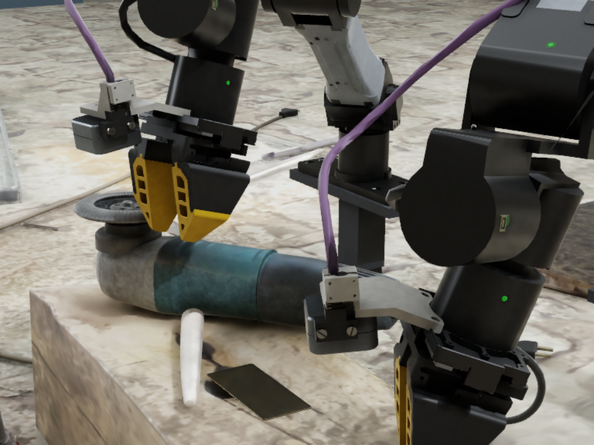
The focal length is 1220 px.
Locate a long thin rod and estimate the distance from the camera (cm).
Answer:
(262, 170), 201.4 cm

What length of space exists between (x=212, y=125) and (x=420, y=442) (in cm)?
32.6

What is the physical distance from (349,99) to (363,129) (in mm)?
653

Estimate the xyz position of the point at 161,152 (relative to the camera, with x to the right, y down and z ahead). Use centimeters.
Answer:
(-11.1, -5.7, 99.4)

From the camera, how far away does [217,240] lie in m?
1.699

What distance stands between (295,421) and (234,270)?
195 millimetres

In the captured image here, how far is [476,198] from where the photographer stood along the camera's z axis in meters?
0.627

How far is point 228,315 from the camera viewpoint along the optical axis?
1025 mm

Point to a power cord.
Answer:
(525, 348)

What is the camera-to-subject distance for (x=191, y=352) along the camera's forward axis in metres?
0.920

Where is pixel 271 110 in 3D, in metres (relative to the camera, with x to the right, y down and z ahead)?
(-0.052, -0.229, 2.500)

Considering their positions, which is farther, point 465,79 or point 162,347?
point 465,79

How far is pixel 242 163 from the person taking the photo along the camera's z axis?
0.968m

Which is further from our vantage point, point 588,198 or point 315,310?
point 588,198

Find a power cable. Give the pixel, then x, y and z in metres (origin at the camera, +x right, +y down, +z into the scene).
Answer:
(41, 211), at (-0.378, -0.017, 1.805)

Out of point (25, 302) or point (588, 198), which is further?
point (588, 198)

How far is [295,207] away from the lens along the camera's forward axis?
1.850 m

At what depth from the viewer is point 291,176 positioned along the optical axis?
1.574 metres

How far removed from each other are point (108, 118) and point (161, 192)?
0.106 metres

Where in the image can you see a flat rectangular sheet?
(250, 377)

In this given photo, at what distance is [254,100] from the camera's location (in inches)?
102.14
